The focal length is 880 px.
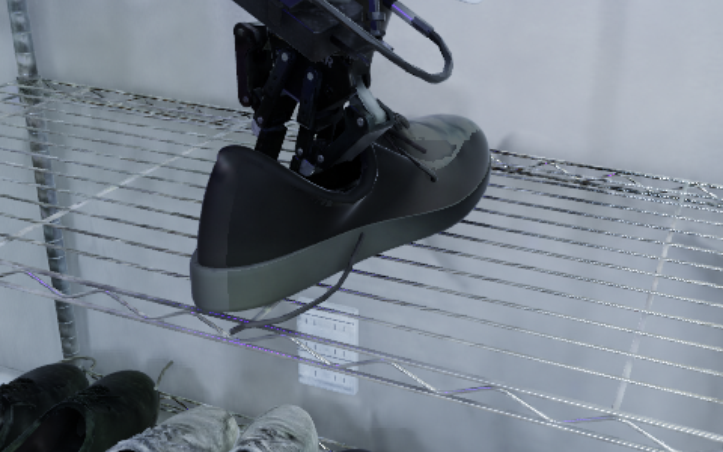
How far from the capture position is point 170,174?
114.0 cm

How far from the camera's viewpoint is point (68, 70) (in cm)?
114.4

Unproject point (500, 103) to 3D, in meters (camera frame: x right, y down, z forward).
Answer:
(0.148, -0.131, 0.921)

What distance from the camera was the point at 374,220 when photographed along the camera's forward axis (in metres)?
0.66

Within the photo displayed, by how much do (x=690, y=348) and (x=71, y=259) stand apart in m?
0.84

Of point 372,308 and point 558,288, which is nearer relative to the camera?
point 558,288

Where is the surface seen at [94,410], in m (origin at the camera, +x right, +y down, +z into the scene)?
(-0.312, 0.217, 1.073)

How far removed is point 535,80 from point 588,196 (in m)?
0.14

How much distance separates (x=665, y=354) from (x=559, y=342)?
4.67 inches

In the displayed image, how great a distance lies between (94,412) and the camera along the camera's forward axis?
1072 millimetres

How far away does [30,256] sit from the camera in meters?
1.30

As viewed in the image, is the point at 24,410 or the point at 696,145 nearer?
the point at 696,145

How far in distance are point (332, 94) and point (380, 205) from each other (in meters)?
0.10

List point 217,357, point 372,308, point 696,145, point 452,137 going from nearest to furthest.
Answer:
point 452,137 → point 696,145 → point 372,308 → point 217,357

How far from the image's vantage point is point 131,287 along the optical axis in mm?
1242

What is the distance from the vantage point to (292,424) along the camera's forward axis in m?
1.09

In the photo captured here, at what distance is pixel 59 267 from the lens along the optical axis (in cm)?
123.3
